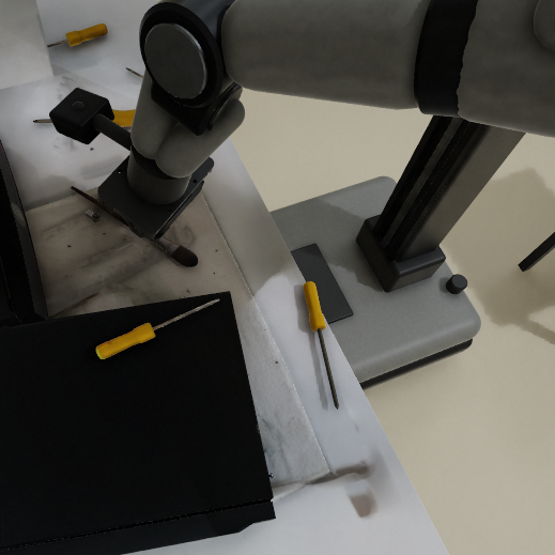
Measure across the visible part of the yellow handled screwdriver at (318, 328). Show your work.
Real size ≈ 14.0 cm
Opposite edges: (307, 282), (338, 408)
Size in the image = √((338 - 307)² + (408 - 282)²) = 130 px
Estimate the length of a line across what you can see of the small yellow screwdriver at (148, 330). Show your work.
Real size ≈ 12.4 cm
Opposite edges: (97, 353), (219, 299)
Size in the image = √((219 - 97)² + (353 - 299)²) = 133 px
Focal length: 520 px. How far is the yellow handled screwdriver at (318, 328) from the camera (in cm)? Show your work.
Depth = focal length × real size / size in the image = 520 × 14.0 / 130 = 56.0 cm
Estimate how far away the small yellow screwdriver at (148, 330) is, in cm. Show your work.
Depth = focal length × real size / size in the image = 520 × 12.4 / 133 = 48.5 cm
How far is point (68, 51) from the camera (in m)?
0.692
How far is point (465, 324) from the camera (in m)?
1.179
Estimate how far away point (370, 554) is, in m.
0.483
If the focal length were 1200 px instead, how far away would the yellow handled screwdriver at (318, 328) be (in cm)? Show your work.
Depth = focal length × real size / size in the image = 1200 × 14.0 / 130 = 129.2 cm
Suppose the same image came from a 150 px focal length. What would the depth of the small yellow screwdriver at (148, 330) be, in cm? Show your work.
Depth = focal length × real size / size in the image = 150 × 12.4 / 133 = 14.0 cm
